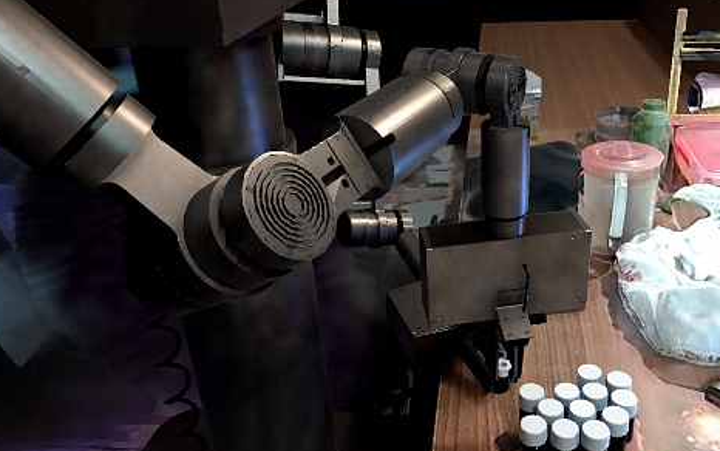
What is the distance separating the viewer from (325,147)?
1.444 feet

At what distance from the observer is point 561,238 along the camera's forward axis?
61.5cm

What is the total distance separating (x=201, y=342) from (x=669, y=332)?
540mm

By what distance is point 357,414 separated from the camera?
1.268 meters

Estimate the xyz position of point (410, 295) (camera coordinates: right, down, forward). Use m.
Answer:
(0.063, 0.086, 0.863)

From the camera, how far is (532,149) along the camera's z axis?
1294 millimetres

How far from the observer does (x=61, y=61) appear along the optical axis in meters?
0.379

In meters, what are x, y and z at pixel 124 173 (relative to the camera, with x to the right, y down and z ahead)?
(-0.129, -0.029, 0.411)

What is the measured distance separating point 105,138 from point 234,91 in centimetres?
31.6

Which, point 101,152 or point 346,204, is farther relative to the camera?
point 346,204

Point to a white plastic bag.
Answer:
(717,298)

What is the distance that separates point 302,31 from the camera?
93.5 cm

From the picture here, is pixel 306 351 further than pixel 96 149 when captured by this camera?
Yes

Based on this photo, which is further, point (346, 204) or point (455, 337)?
point (455, 337)

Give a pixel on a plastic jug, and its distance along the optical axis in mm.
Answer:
(603, 209), 987 mm

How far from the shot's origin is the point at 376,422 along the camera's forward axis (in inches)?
48.99

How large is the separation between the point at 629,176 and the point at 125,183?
2.403 ft

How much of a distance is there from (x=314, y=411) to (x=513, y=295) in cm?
35.6

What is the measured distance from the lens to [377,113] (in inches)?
18.09
